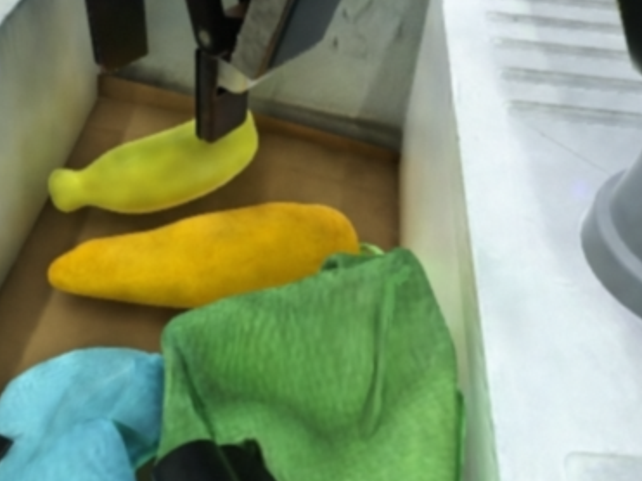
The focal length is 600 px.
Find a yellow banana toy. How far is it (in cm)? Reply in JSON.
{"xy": [189, 165], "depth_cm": 23.5}
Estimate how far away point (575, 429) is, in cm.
10.7
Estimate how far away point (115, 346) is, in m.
0.207
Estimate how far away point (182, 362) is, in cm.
12.7
